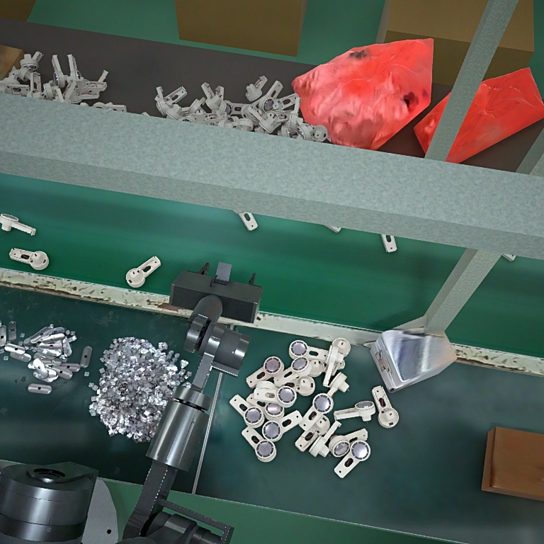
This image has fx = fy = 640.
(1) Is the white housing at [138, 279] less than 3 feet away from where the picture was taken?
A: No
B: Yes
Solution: A
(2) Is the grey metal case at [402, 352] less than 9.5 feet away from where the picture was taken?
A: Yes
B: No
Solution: A
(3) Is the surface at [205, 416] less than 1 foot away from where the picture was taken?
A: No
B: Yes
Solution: A
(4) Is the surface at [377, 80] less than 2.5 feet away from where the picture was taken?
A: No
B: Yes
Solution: A
